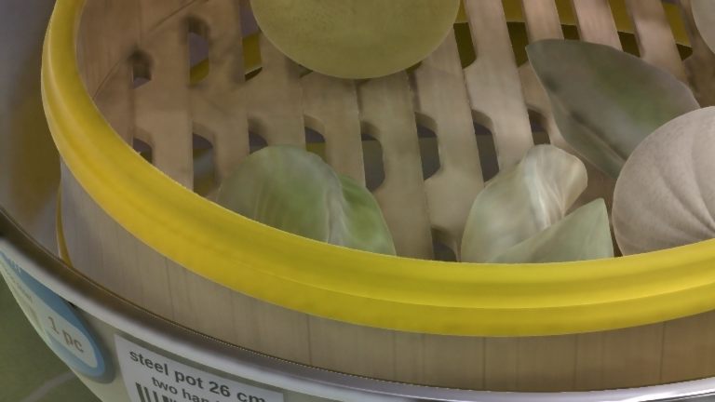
| lens-to-spot at 246,328 distance | 533 mm. |
| camera-to-spot at 88,194 distance | 554 mm. |
| camera depth of the spot at 618,250 | 578 mm. |
| depth reading for the spot at 222,115 | 628 mm. |
